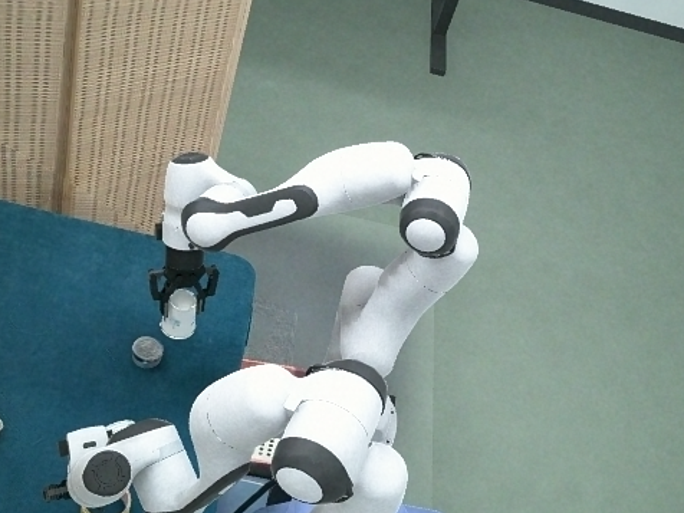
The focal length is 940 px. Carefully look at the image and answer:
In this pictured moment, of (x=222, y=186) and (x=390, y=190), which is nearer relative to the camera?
(x=390, y=190)

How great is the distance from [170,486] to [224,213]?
1.539ft

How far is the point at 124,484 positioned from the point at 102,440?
6.55 inches

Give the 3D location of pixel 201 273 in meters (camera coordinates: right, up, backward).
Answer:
(-0.277, -0.034, -1.875)

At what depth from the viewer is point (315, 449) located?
1.207m

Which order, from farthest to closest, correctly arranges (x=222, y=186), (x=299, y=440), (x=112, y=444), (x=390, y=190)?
(x=222, y=186) → (x=390, y=190) → (x=112, y=444) → (x=299, y=440)

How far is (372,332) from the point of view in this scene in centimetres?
175.9

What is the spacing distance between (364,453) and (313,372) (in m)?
0.135

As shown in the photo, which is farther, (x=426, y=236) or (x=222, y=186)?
(x=222, y=186)

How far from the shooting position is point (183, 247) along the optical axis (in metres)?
1.798

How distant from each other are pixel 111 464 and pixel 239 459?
8.38 inches

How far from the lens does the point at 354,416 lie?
1255mm

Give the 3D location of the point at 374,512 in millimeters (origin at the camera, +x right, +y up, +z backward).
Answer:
(45, -353, -1296)

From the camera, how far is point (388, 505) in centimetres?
129.4

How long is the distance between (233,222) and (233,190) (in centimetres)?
9.7

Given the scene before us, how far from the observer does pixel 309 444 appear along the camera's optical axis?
1210 mm

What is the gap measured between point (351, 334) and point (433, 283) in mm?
198

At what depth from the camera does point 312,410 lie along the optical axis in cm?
125.3

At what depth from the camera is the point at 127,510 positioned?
5.902ft

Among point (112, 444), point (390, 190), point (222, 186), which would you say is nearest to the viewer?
point (112, 444)

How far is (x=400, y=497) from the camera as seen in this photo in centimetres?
130.6

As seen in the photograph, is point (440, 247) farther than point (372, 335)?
No

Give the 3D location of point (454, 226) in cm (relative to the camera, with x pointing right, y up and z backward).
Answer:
(18.8, 5.0, -156.8)
